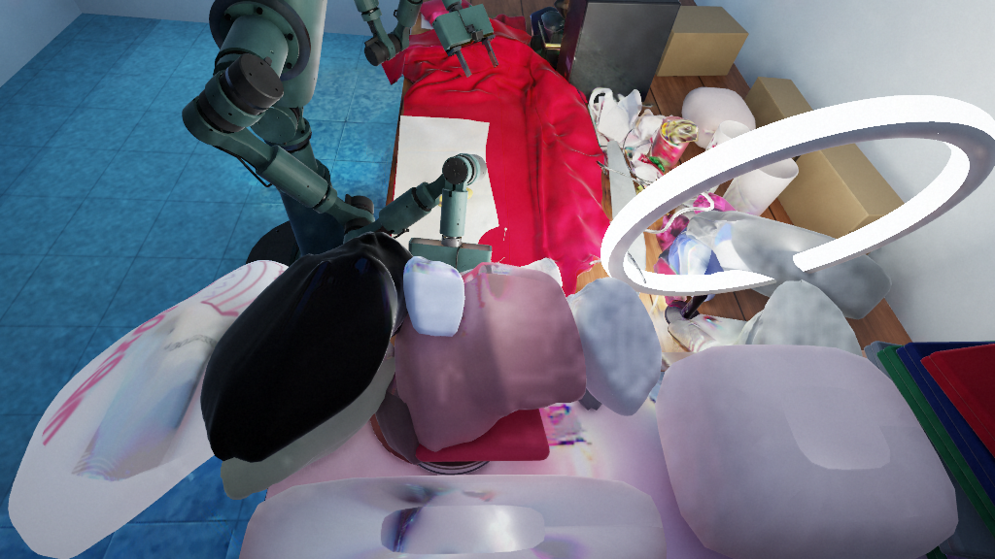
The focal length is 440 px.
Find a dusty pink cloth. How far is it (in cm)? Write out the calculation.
Pixel: (447, 395)
Endpoints: (396, 382), (573, 315)
Size in the image = sqrt((573 - 396)^2 + (382 - 315)^2) = 189 px
Physical size ≈ 24.3 cm
Depth = focal length * physical size / size in the image = 440 * 24.3 / 189 = 56.6 cm
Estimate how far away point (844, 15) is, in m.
1.27
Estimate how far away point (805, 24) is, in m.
1.42
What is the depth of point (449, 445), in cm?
56.4
